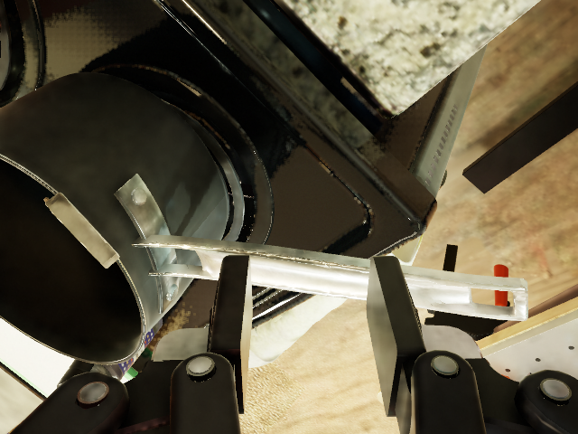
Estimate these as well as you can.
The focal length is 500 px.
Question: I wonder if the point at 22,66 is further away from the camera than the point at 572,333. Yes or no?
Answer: No.

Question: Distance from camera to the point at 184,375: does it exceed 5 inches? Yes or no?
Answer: No.

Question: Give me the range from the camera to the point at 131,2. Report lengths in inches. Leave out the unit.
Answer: 12.2

